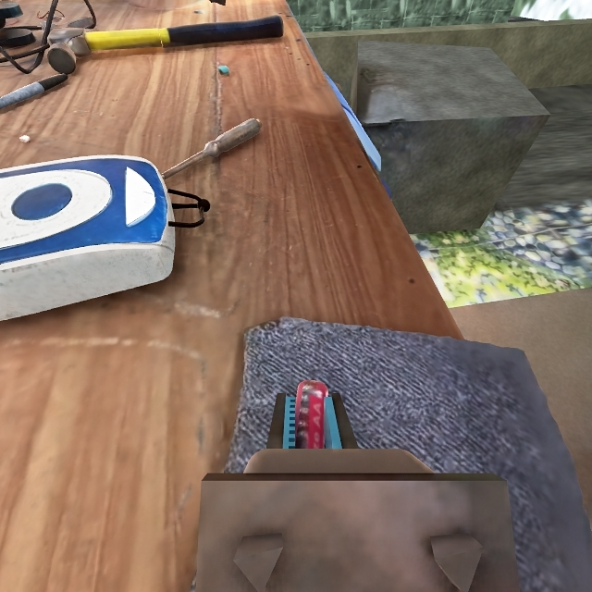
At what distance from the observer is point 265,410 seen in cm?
16.5

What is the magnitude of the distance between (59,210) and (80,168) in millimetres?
44

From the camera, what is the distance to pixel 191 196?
0.237 metres

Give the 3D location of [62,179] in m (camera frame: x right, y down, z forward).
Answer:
(-0.148, -0.074, 0.207)

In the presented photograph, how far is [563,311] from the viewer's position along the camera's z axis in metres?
0.495

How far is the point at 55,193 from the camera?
0.197m

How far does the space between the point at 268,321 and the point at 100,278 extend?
100mm

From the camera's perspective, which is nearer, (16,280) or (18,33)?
(16,280)

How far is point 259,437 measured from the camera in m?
0.157

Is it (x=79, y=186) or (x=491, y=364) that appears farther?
(x=79, y=186)

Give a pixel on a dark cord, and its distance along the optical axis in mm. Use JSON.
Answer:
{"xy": [43, 25], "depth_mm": 472}

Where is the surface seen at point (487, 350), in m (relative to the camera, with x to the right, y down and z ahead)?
(0.101, 0.028, 0.171)

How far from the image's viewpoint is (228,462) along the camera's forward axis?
151 mm

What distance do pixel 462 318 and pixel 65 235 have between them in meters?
0.488

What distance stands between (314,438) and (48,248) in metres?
0.171

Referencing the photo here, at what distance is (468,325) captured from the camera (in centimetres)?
47.9

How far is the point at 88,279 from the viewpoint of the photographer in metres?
0.185

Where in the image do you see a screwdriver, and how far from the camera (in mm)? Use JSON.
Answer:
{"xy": [240, 137], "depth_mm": 310}

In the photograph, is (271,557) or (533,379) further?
(533,379)
